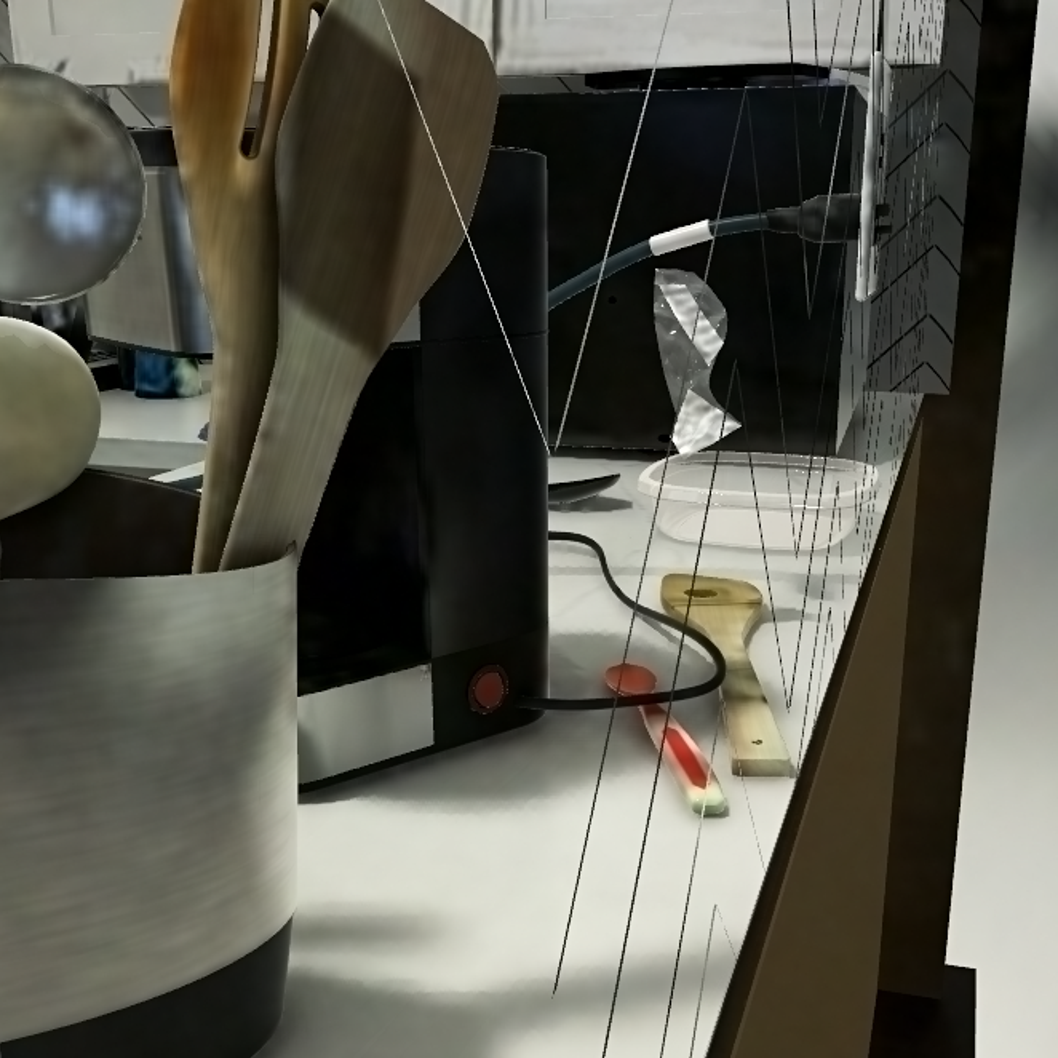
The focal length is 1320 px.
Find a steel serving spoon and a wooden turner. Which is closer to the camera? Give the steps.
Steel serving spoon: pixel (31, 234), depth ≈ 39.4 cm
Wooden turner: pixel (334, 298), depth ≈ 35.6 cm
Compare the depths: 35.6 < 39.4
Closer to the camera: wooden turner
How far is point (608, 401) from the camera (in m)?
1.244
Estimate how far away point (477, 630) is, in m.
0.569
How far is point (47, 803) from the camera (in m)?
0.299
